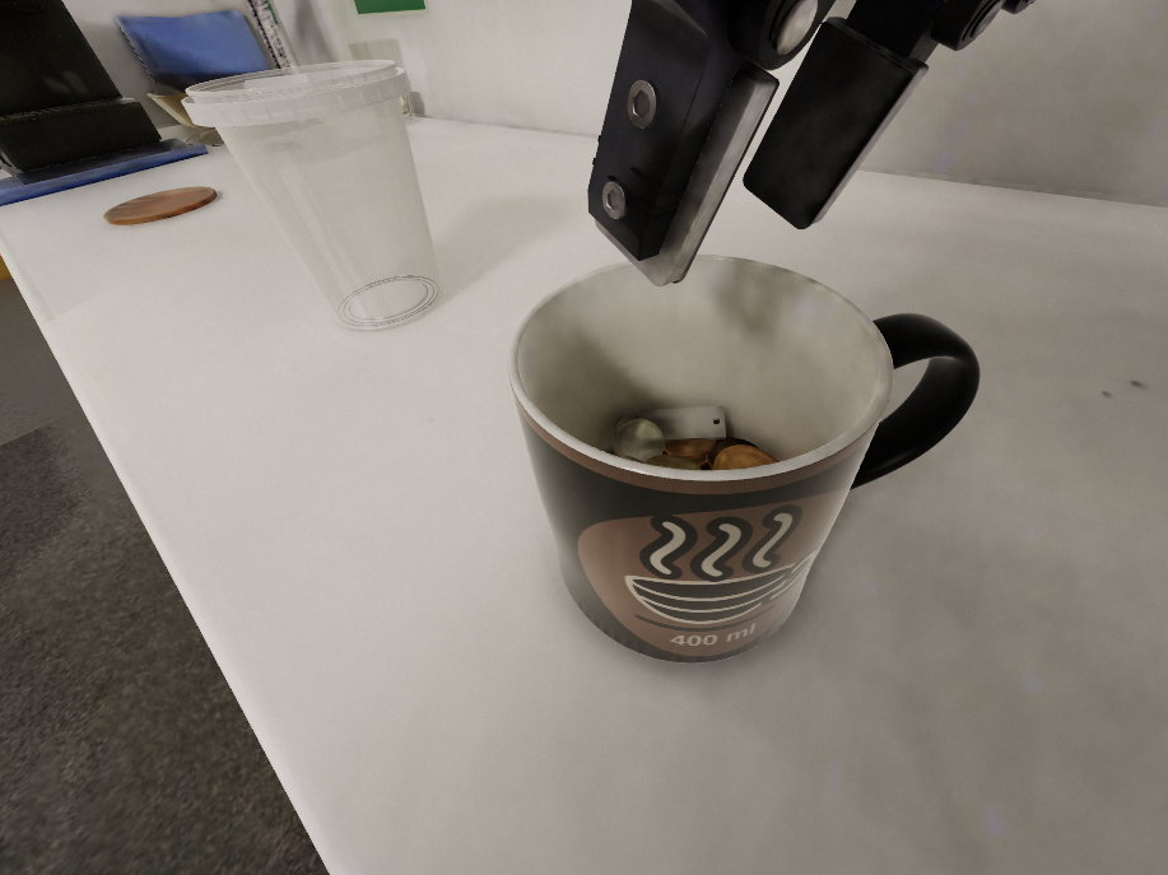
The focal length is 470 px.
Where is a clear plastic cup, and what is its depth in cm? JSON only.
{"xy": [306, 180], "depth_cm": 23.1}
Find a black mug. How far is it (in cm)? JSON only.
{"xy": [749, 335], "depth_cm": 15.4}
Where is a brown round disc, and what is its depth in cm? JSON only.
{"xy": [192, 200], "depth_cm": 52.5}
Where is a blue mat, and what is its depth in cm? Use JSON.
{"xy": [9, 186], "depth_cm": 66.0}
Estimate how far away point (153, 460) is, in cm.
22.3
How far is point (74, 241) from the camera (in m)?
0.469
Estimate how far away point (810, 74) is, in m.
0.100
